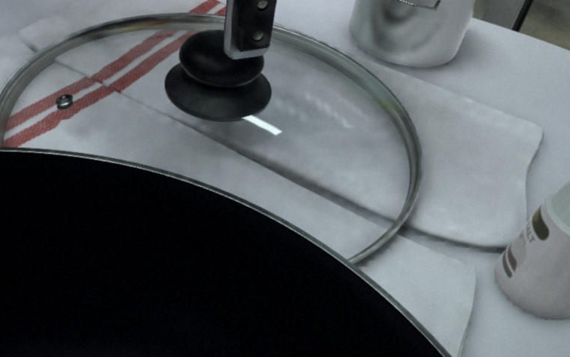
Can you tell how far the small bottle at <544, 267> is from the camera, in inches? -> 10.6
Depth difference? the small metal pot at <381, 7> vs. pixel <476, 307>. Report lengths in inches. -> 5.6
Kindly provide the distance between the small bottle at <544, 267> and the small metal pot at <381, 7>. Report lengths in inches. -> 9.1
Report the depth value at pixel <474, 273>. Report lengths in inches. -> 11.4
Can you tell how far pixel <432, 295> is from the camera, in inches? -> 10.8
